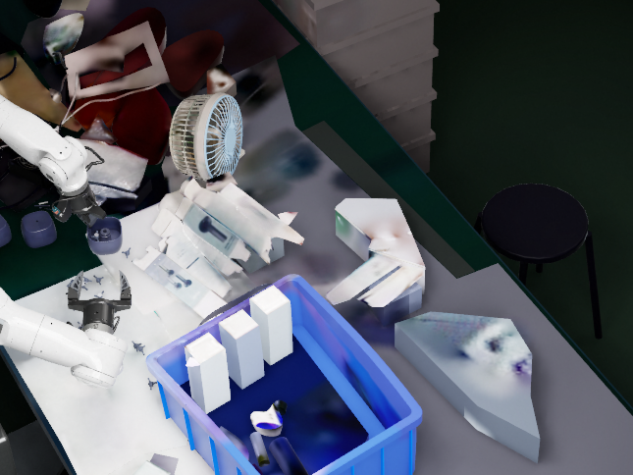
Measured from the camera, the white table fan at (198, 148) is 4.59 m away.
From the look of it, the point at (157, 77) is 4.86 m from the camera.
The camera is separated from the flat carton at (209, 298) by 4.44 m.
In this photo, of the slate-blue housing at (107, 237) and the point at (311, 74), the more distant one is the point at (311, 74).
The range from the camera to the standing carton at (249, 359) is 4.15 m.
The point at (473, 349) has a depth from the camera of 4.21 m.
The real-world distance between the flat carton at (209, 298) and the standing carton at (249, 359) is approximately 0.34 m.
